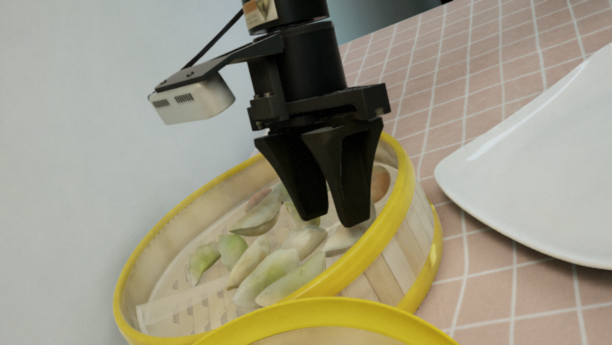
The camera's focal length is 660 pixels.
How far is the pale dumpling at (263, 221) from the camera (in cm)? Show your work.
Actual span: about 2.4 cm
Edges: (252, 209), (270, 229)
Span in the image = sqrt((270 - 252)^2 + (229 - 209)^2) = 27 px
Depth = focal length * actual span / span in the image = 660 * 2.4 / 27 = 58.7 cm
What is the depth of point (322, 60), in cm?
43.7
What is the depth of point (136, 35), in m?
0.694
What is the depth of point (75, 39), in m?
0.611
